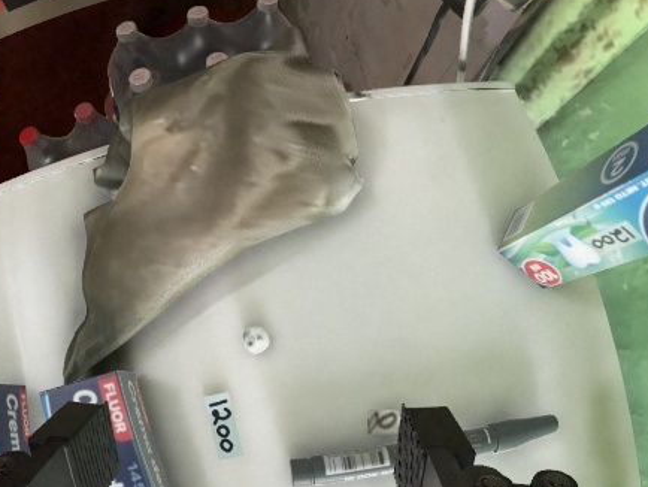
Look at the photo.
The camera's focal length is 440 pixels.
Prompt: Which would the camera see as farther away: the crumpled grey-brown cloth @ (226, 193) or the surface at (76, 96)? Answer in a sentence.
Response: That would be the surface at (76, 96).

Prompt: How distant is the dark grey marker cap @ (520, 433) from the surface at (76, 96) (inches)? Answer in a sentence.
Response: That's roughly 59.5 in.

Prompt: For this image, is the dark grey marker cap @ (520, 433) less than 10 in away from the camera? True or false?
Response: True.

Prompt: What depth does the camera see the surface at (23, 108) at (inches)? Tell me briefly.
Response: 47.4 in.

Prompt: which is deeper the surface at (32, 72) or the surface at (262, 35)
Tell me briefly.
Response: The surface at (32, 72), I'd say.

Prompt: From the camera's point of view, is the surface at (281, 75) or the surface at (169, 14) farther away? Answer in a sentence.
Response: The surface at (169, 14), it's more distant.

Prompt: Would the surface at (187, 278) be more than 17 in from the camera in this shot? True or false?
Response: False.

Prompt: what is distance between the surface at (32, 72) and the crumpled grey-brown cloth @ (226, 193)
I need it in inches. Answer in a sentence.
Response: The distance is about 62.1 in.

